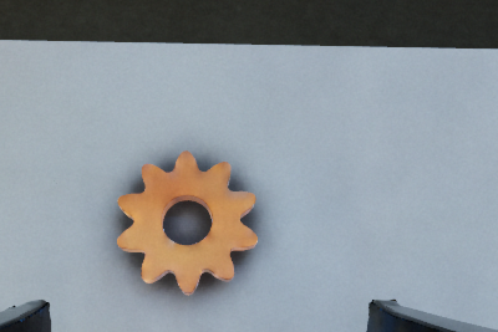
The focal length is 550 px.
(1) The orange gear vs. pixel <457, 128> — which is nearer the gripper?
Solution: Nearer: the orange gear
